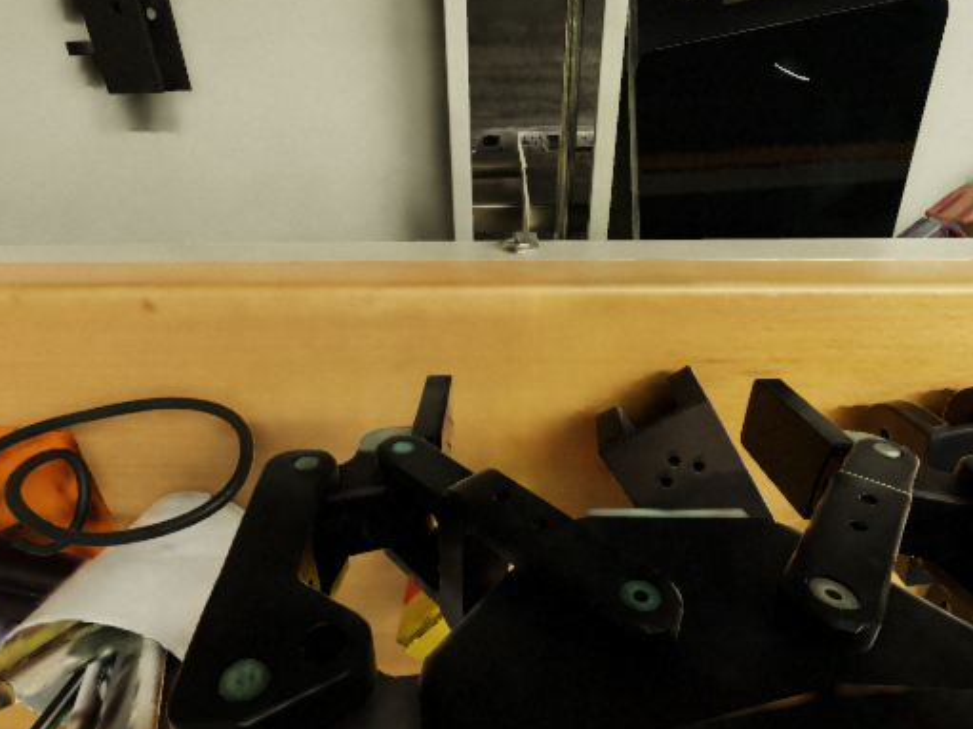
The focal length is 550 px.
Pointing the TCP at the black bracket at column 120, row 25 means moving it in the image up.
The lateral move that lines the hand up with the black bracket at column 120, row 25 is 22 cm to the left.
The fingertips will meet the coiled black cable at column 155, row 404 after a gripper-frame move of 18 cm to the left, 4 cm down and 7 cm forward.
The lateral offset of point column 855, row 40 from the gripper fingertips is 15 cm to the right.
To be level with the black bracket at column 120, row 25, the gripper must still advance 19 cm.
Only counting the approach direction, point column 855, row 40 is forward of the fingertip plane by 16 cm.
